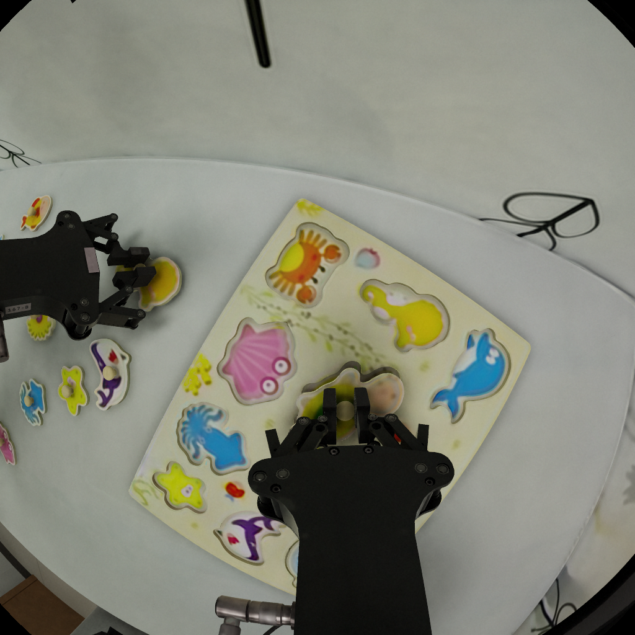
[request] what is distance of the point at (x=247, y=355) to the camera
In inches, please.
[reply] The distance from the camera to the point at (x=247, y=355) is 8.2 inches.
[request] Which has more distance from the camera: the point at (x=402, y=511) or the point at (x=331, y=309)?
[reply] Comparing the point at (x=331, y=309) with the point at (x=402, y=511), the object at greater depth is the point at (x=331, y=309).
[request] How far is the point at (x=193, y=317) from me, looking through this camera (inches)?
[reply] The camera's distance to the point at (x=193, y=317) comes out to 8.5 inches.
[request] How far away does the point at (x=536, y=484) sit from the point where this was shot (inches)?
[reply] In this image, the depth of the point at (x=536, y=484) is roughly 7.6 inches.
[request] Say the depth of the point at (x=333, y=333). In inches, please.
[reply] The point at (x=333, y=333) appears at a camera distance of 8.0 inches.
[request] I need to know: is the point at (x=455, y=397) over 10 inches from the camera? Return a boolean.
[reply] False
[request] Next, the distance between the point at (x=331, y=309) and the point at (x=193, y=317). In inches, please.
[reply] The actual distance between the point at (x=331, y=309) and the point at (x=193, y=317) is close to 4.2 inches.
